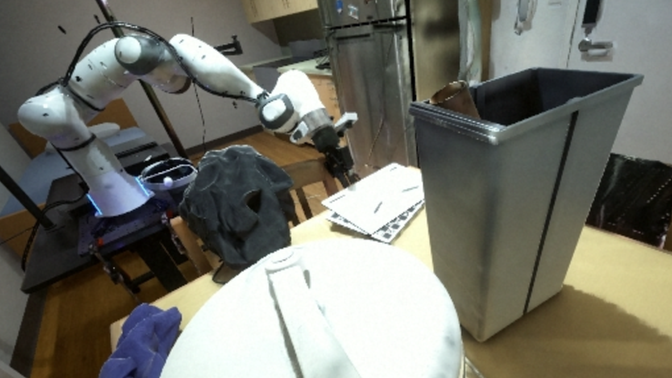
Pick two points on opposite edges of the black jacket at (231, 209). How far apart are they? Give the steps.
Physical size ≈ 28.3 cm
Opposite edges: (192, 230), (292, 179)
Size in the image = √((292 - 192)² + (230 - 179)²) = 112 px
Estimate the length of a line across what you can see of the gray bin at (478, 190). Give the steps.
Physical size ≈ 36.7 cm
Opposite edges: (522, 70), (557, 293)
Size in the image = √((557 - 522)² + (293 - 70)²) = 226 px
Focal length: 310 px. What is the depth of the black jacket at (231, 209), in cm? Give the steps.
Distance from the camera = focal length · physical size / size in the image = 310 · 28.3 / 112 = 78.3 cm
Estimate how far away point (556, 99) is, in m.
0.43
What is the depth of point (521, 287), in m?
0.46
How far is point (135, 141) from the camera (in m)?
1.64
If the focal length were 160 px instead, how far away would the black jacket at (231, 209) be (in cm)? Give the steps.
Distance from the camera = focal length · physical size / size in the image = 160 · 28.3 / 112 = 40.4 cm
